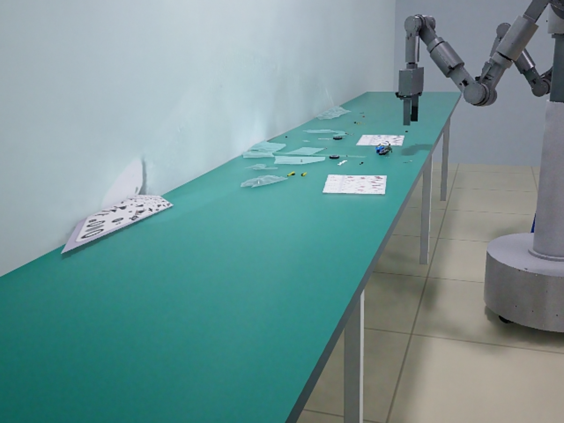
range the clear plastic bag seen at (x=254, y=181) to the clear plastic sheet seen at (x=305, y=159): 1.2 ft.
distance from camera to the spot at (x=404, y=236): 11.6 ft.
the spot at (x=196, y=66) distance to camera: 5.9 ft.
